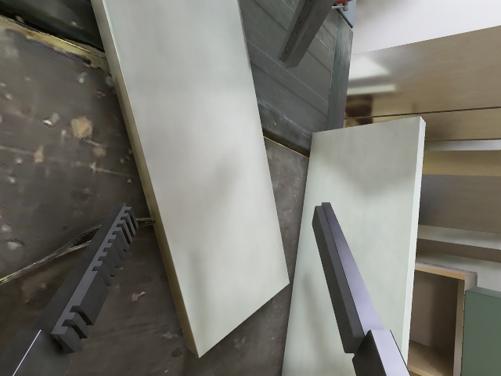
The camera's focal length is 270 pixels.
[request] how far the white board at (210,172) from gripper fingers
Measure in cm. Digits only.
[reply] 10.8
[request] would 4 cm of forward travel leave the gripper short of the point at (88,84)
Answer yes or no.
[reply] Yes
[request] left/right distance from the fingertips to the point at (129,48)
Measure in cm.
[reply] left: 6.8
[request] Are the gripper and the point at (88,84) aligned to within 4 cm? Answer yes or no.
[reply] No
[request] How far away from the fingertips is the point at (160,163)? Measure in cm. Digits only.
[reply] 9.5
